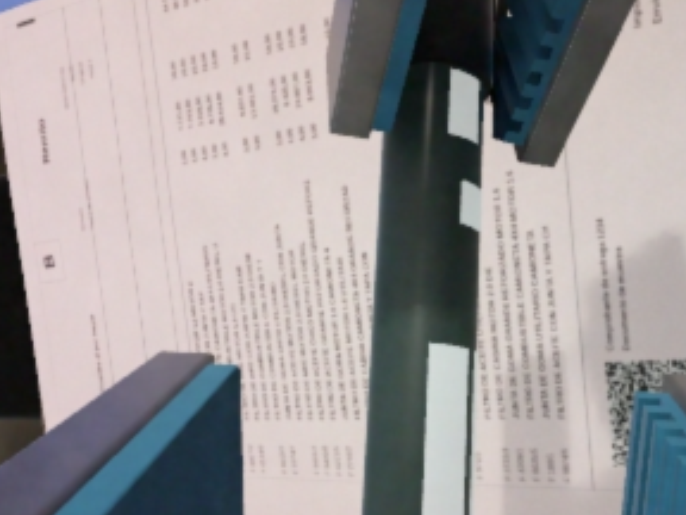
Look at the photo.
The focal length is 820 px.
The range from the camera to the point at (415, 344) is 11 cm.
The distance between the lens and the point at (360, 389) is 27 cm.
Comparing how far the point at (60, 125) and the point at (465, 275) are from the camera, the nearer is the point at (465, 275).
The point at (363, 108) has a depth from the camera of 12 cm.
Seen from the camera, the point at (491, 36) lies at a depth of 13 cm.
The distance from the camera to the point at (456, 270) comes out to 12 cm.
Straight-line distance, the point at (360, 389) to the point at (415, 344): 16 cm.
